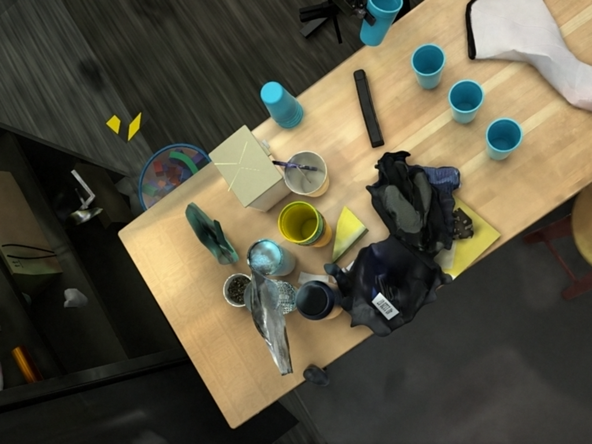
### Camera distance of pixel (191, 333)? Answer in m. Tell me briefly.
1.49 m from the camera.

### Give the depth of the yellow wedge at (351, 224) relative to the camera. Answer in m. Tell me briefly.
Somewhere near 1.39 m.

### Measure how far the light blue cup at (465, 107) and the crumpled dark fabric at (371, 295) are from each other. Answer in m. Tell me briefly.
Straight line: 0.50 m.

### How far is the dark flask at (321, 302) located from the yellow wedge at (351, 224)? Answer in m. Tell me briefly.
Estimated: 0.23 m.

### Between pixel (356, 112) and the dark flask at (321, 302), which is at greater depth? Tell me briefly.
pixel (356, 112)

